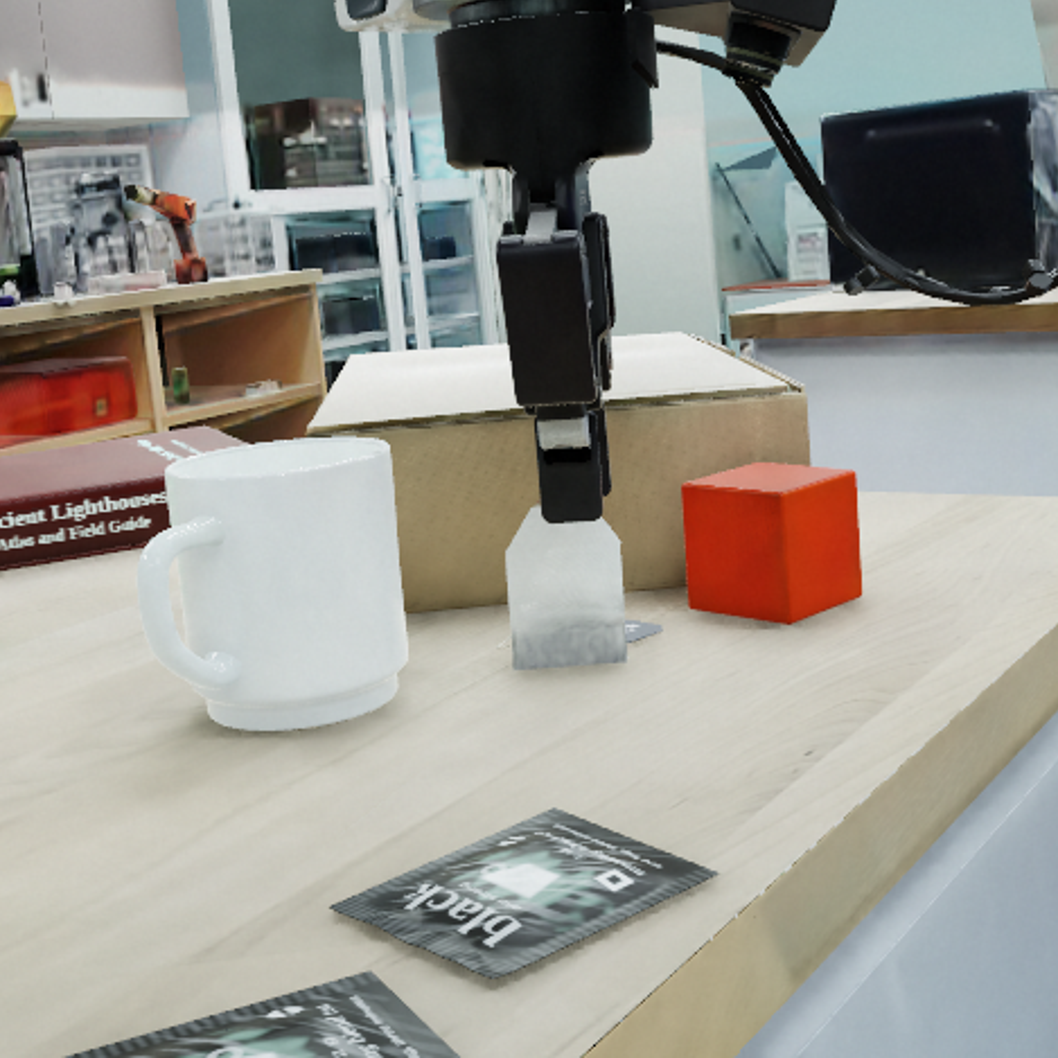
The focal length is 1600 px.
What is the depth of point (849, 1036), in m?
0.438
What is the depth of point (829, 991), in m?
0.442
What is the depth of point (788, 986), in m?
0.399
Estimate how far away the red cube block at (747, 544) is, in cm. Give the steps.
Physical span ≈ 6.9 cm
Edge pixels: (685, 548), (859, 539)
Span in the image = √((859 − 685)² + (548 − 539)²) = 174 px
Depth = focal length × physical span ÷ span in the image = 1600 × 6.9 ÷ 174 = 63.4 cm
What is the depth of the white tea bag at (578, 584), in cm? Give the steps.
Physical span ≈ 4.2 cm
Edge pixels: (507, 589), (622, 581)
Span in the image = √((622 − 507)² + (589 − 581)²) = 115 px
Depth = focal length × physical span ÷ span in the image = 1600 × 4.2 ÷ 115 = 58.4 cm
